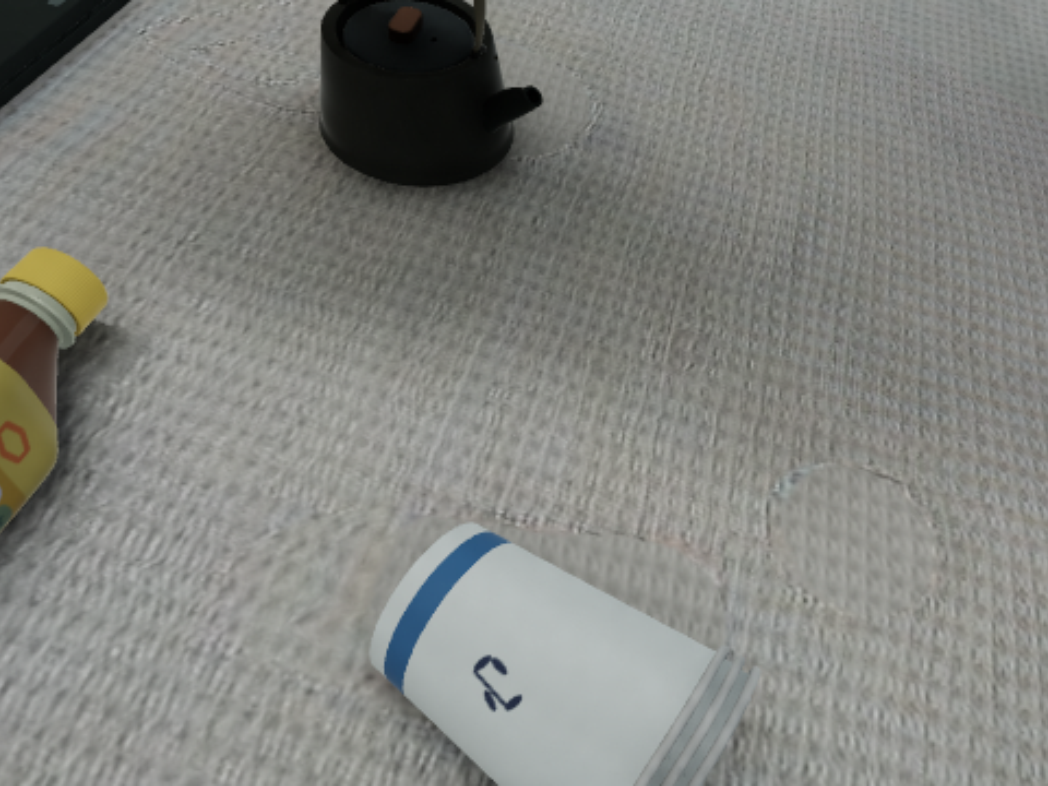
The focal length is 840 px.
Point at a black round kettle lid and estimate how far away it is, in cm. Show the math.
Pixel: (409, 31)
Opposite edges: (343, 36), (473, 36)
Span in the image = 473 - 343 = 130 px
Actual span ≈ 6.1 cm
Depth = focal length · actual span / span in the image = 840 · 6.1 / 130 = 39.4 cm
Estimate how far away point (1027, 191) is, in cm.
47.6
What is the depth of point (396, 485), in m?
0.32
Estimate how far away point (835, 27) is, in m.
0.56
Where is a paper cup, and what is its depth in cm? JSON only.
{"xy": [701, 763], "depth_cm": 20.6}
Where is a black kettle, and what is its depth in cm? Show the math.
Pixel: (472, 94)
Opposite edges: (318, 93), (540, 93)
Span in the image = 540 - 318 = 222 px
Actual span ≈ 10.6 cm
Depth = focal length · actual span / span in the image = 840 · 10.6 / 222 = 40.1 cm
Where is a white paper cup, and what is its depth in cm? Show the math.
Pixel: (525, 669)
Opposite edges: (386, 605), (671, 744)
Span in the image = √((671 - 386)² + (744 - 605)²) = 317 px
Actual span ≈ 8.8 cm
Depth = focal length · actual span / span in the image = 840 · 8.8 / 317 = 23.3 cm
